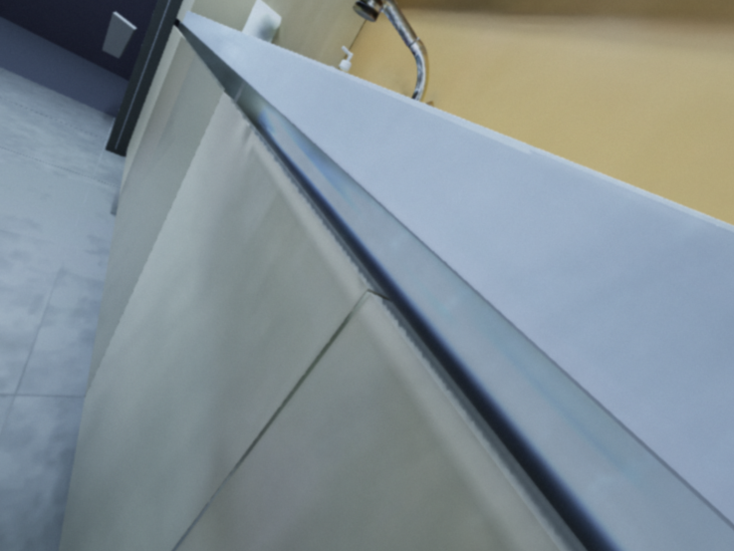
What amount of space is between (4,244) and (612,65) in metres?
1.612

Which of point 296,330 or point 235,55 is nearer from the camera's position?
point 296,330

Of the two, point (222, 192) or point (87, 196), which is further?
point (87, 196)

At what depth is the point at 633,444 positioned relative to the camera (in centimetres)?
11.6

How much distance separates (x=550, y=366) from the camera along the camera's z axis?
5.25 inches

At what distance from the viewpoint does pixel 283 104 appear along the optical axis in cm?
26.4

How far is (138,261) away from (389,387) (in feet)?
2.177

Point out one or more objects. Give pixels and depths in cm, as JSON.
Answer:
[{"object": "cabinet door", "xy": [253, 267], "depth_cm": 26.3}]

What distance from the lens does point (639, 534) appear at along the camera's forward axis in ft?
0.365

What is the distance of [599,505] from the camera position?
0.387ft

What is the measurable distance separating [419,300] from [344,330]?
0.131 ft

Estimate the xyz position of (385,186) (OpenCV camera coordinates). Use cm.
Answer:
(0.6, -4.1, 15.8)

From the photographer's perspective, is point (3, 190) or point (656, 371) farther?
point (3, 190)

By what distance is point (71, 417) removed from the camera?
704 millimetres

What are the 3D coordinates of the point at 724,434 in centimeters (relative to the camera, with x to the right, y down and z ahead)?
(6.5, 2.9, 7.9)

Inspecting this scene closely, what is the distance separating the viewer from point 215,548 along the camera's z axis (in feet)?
0.690

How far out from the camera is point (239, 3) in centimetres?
113.8

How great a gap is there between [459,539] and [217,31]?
2.429 ft
